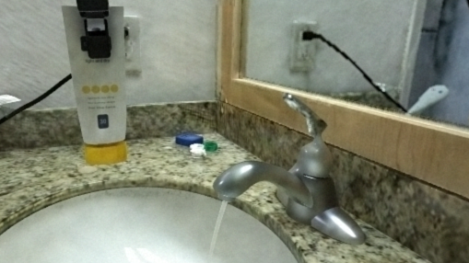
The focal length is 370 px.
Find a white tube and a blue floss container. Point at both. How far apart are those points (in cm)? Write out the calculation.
White tube: pixel (87, 77), depth ≈ 37.8 cm
Blue floss container: pixel (199, 140), depth ≈ 78.2 cm
Offset across the image ≈ 11.9 cm
Depth offset = 78.2 - 37.8 = 40.4 cm
Straight-line distance = sqrt(offset across the image^2 + depth offset^2) = sqrt(11.9^2 + 40.4^2) = 42.1 cm
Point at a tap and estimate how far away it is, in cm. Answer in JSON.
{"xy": [330, 219], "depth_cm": 44.0}
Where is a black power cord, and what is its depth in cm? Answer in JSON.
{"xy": [40, 99], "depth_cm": 67.1}
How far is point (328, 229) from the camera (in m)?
0.434
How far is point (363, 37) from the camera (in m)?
0.459
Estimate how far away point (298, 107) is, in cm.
40.7
